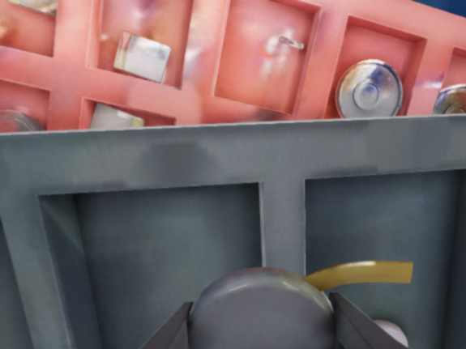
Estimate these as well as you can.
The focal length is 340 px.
Width-wise, the small silvery block located at column 128, row 57 comes in at 3 cm.
